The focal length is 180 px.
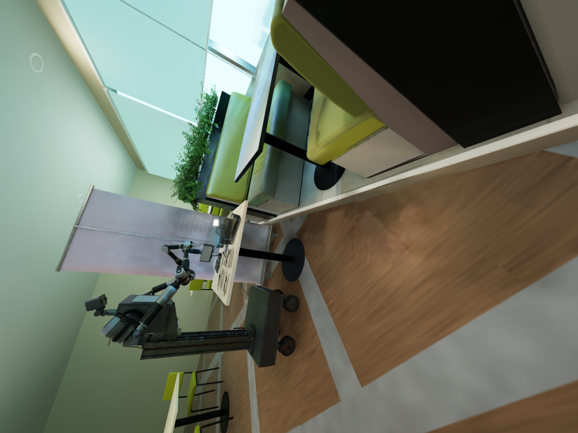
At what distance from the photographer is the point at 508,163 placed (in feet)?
2.505

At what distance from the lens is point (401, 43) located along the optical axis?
474 millimetres

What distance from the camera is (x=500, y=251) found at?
72.8 cm

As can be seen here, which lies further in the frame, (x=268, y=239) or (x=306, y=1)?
(x=268, y=239)

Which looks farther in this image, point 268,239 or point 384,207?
point 268,239

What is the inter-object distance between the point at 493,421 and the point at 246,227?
2396 millimetres

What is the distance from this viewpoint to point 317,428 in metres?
1.285

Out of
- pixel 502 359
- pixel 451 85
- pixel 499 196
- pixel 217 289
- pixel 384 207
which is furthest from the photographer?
pixel 217 289

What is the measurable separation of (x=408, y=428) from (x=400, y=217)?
1010 mm

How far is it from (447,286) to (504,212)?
0.379 metres

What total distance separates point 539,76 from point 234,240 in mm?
1650

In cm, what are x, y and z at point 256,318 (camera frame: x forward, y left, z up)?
(166.5, 29.5, -91.7)

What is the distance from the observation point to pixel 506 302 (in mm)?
685

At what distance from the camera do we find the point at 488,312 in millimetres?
719

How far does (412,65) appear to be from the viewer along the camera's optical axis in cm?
51.9

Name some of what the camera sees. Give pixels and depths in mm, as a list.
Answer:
- translucent cutlery tray [226,232]: 1589 mm

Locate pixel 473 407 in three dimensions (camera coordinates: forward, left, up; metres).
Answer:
(0.698, -0.696, -0.720)

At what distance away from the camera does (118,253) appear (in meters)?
1.871
